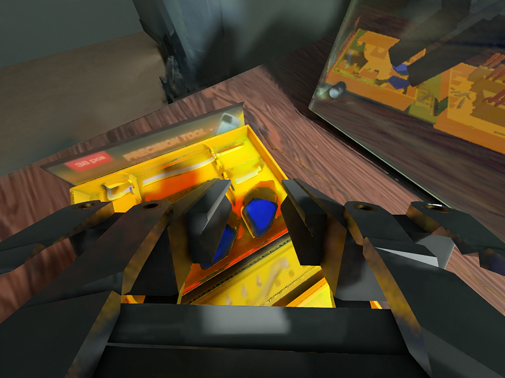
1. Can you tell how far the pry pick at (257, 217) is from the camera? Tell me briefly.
About 4.6 inches from the camera.
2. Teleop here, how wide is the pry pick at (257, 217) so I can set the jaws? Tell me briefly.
I'd estimate 1.0 inches.
